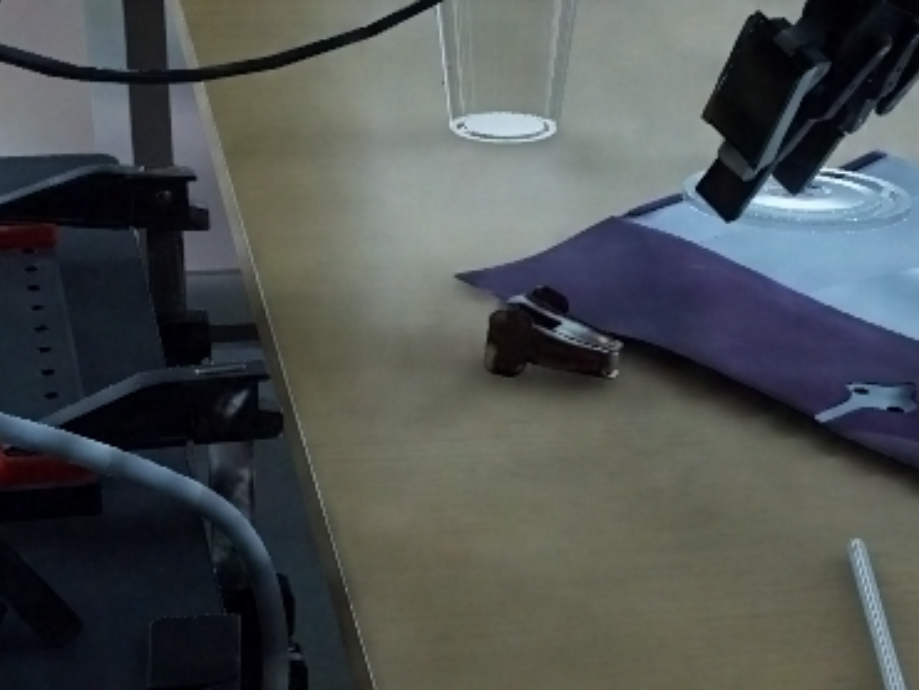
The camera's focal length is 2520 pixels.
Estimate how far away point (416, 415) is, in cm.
102.1
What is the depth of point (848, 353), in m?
1.074
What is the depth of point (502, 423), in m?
1.016
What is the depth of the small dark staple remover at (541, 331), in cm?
108.3
